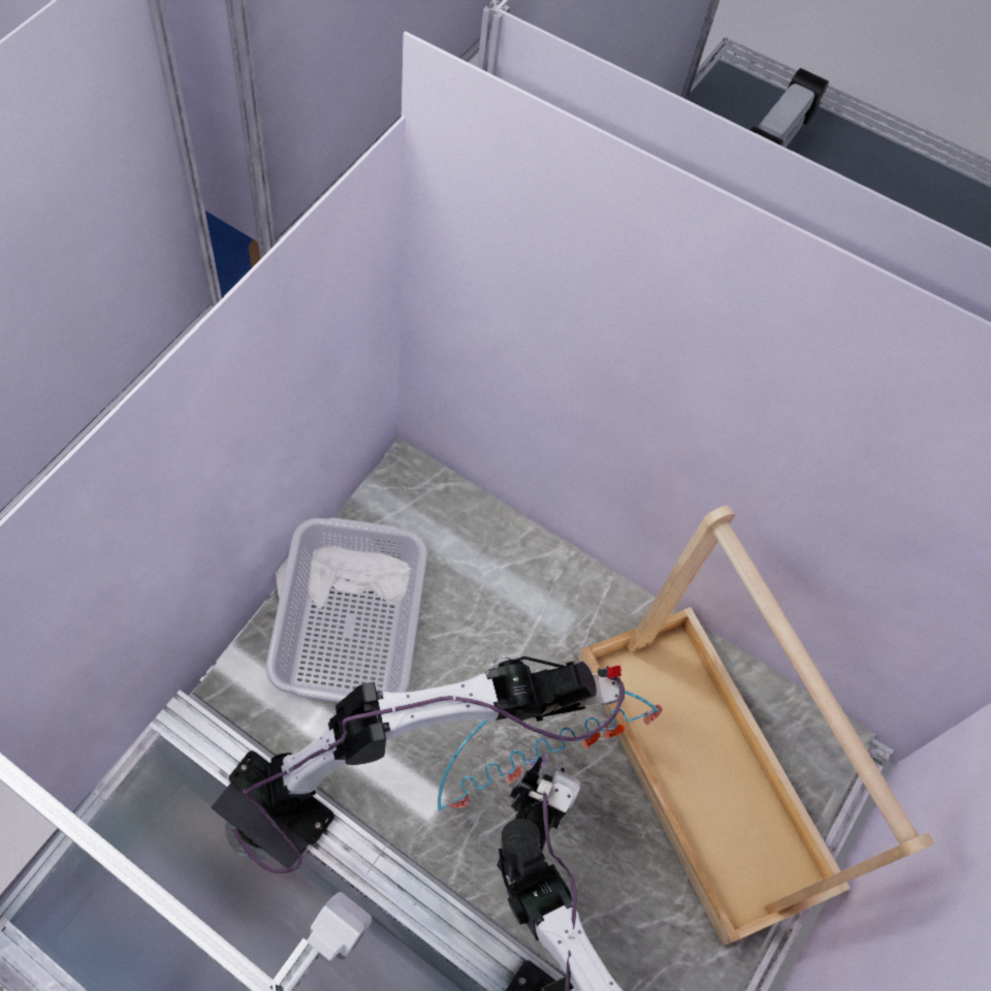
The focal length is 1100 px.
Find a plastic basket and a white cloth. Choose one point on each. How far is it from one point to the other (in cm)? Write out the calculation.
Plastic basket: at (392, 680), depth ≈ 208.8 cm
White cloth: at (339, 575), depth ≈ 221.1 cm
Difference in the image plane ≈ 21.9 cm
Depth difference = 221.1 - 208.8 = 12.3 cm
Distance = √(difference in the image plane² + depth difference²) = √(21.9² + 12.3²) = 25.1 cm
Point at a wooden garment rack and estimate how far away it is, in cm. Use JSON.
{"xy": [726, 779], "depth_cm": 203.7}
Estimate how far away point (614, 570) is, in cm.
224.1
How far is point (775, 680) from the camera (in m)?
2.134
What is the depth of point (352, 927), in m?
1.014
